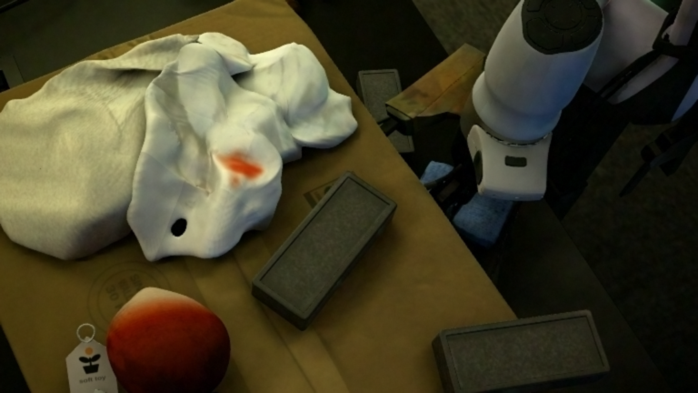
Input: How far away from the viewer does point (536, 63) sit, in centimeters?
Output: 69.9
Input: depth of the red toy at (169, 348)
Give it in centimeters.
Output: 55.2
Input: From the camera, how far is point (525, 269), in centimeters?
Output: 99.0
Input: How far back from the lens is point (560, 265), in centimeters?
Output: 99.8
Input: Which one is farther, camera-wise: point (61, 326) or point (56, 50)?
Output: point (56, 50)
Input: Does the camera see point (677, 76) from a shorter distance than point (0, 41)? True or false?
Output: True.
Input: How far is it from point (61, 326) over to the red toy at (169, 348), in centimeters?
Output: 12.2
